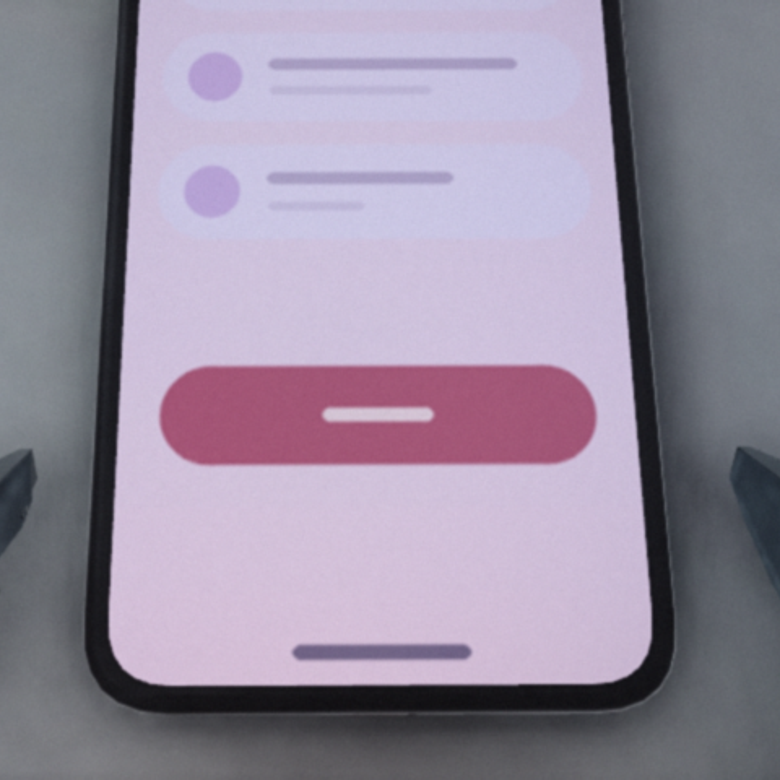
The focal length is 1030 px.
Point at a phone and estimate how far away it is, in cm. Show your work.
Position in the image: (332, 296)
Edge pixels: (97, 357), (652, 357)
Size in the image = 652 - 97 = 555 px
True size ≈ 7.3 cm
Distance = focal length * true size / size in the image = 1030 * 7.3 / 555 = 13.5 cm
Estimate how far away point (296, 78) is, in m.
0.146
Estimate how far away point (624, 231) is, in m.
0.140
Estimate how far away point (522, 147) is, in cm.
14.3
